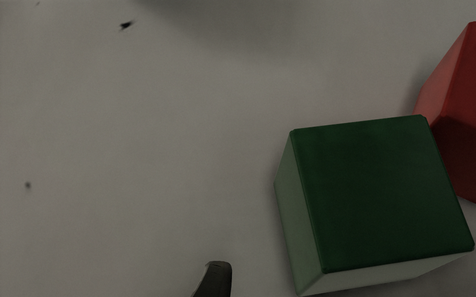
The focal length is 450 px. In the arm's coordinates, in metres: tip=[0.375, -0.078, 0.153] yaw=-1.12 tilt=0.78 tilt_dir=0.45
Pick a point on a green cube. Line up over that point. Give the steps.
Green cube: at (345, 184)
Where the gripper would land: below the picture
Gap right in the picture ≈ -0.004 m
Gap up in the picture ≈ 0.037 m
Picture right, in the arm's axes = (cos(yaw), sin(yaw)) = (cos(-1.12), sin(-1.12)) = (0.436, -0.900)
Picture up, in the arm's axes = (-sin(yaw), cos(yaw)) = (0.900, 0.436)
Move = gap right · picture right + gap up · picture up = -0.004 · (0.436, -0.900) + 0.037 · (0.900, 0.436) = (0.032, 0.020) m
New position = tip + move = (0.375, -0.078) + (0.032, 0.020) = (0.407, -0.058) m
Length of the move = √(0.032² + 0.020²) = 0.038 m
Lined up to begin with (within 0.02 m)? 0.038 ≥ 0.02, so no
